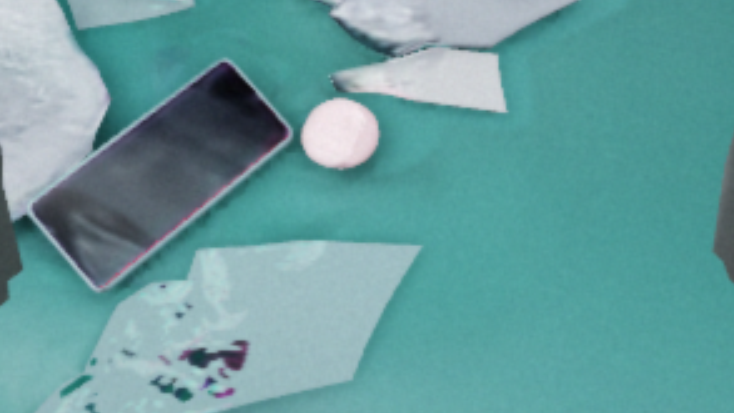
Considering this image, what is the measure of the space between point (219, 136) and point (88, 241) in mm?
105

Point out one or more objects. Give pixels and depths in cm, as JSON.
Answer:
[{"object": "pink ovoid", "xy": [336, 136], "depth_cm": 48.1}, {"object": "dark rectangular slab", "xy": [159, 161], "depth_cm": 47.6}]

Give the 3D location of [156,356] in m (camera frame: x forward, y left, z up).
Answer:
(0.449, 0.127, -0.090)

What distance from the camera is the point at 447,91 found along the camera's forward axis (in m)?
0.513

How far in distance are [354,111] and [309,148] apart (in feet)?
0.131

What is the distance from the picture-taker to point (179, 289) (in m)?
0.468

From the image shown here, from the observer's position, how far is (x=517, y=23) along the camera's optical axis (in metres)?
0.527

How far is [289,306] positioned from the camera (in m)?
0.459

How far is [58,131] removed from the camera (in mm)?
473

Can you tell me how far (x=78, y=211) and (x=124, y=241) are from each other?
0.034 metres

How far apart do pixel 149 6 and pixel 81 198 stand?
0.160 meters

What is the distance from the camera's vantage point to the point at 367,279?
0.470m

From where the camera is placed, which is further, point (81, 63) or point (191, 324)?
point (81, 63)

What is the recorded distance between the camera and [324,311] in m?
0.461

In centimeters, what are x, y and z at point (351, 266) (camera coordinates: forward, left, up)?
(47.2, 1.0, -3.8)

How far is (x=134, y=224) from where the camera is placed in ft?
1.534
